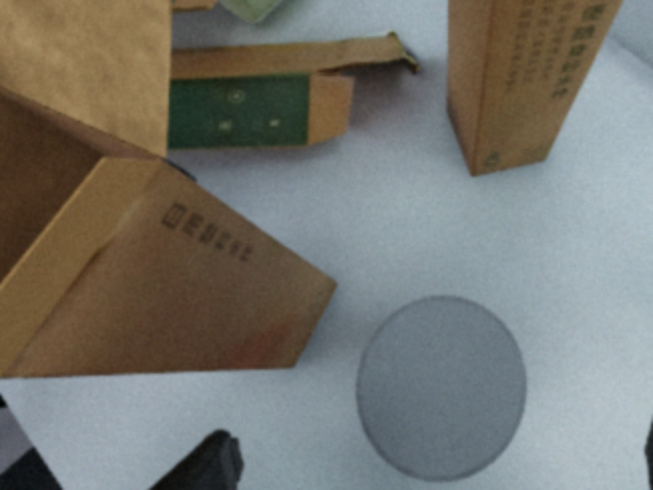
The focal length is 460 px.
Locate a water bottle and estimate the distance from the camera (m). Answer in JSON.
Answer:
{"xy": [437, 372], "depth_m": 0.119}

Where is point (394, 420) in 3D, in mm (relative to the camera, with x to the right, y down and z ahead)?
(21, 42, 119)

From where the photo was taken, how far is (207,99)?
355 mm

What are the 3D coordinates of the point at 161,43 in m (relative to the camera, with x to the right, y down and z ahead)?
(-0.035, -0.051, 0.123)

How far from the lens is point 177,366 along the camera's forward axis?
20.1cm

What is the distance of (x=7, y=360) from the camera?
0.134m

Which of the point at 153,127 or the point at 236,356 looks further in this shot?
the point at 236,356

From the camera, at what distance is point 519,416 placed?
0.111 metres

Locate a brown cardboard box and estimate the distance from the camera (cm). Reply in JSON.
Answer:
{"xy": [77, 286], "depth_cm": 14.0}

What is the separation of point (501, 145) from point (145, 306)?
0.715 ft

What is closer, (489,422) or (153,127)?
(489,422)

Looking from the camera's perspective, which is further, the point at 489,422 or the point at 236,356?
the point at 236,356

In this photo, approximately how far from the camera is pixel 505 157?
29.8 cm

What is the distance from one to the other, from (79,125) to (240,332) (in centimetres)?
11.3

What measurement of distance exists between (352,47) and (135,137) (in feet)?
0.886

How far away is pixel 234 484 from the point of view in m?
0.104

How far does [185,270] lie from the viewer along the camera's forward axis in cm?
17.5

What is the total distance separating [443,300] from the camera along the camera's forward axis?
0.401 ft

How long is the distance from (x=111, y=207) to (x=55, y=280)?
0.062 ft
